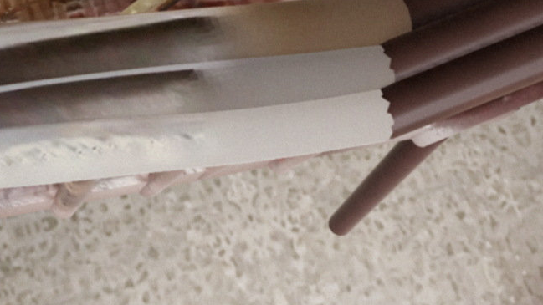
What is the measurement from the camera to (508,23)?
314mm

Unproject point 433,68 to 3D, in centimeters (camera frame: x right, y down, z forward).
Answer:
(5.9, -3.1, 31.3)

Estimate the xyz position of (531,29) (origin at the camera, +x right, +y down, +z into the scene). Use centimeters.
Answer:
(9.4, -4.4, 31.5)

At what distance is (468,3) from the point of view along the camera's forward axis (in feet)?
1.069

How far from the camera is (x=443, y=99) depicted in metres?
0.308

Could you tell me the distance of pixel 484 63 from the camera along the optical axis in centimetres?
31.0

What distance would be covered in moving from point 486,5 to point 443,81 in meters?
0.035

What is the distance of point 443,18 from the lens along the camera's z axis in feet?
1.045

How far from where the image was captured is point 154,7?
0.545 metres

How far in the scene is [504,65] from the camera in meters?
0.309

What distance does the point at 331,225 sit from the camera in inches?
35.03

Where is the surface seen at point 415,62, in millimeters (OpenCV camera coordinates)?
(52, -33, 311)

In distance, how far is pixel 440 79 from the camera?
30.8 centimetres
